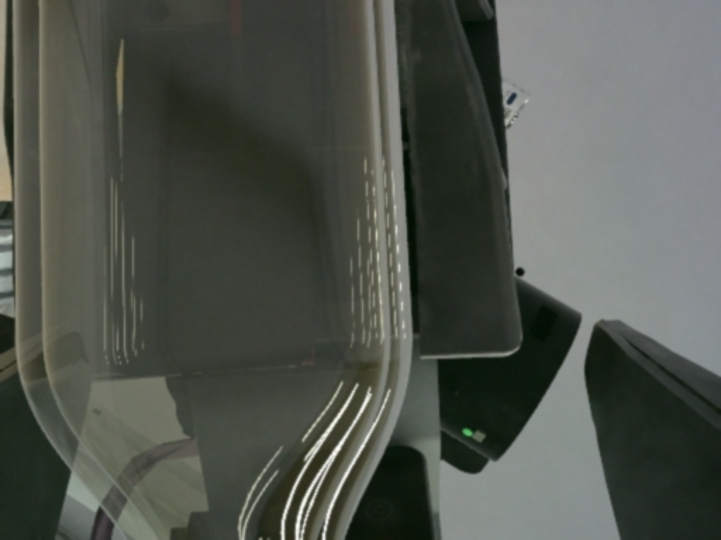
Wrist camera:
[INFO] the surface at <596, 456>/the surface at <454, 103> farther from lens: The surface at <596, 456>
[INFO] farther from lens, the surface at <644, 474> or the surface at <696, 173>: The surface at <696, 173>
[INFO] farther of the surface at <575, 184> and the surface at <717, 492>: The surface at <575, 184>
